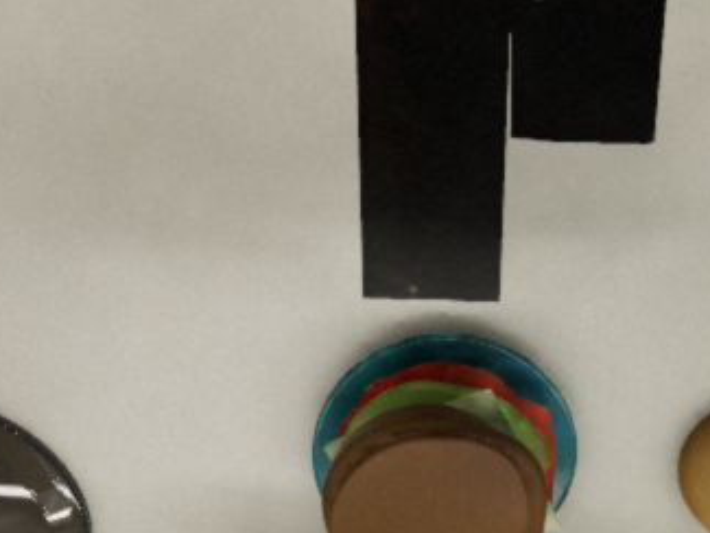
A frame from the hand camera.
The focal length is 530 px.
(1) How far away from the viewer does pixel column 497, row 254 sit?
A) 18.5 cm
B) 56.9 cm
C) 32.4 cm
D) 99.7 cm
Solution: A
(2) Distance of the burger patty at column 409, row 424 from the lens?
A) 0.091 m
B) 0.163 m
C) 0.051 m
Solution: B
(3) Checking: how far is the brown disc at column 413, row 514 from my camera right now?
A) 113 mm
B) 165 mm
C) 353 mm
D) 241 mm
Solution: B
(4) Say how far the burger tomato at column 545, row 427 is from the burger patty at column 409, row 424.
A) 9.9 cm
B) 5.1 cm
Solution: B
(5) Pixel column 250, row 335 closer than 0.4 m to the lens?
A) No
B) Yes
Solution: B
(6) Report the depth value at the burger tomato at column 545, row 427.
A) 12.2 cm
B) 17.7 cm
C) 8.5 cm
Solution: B
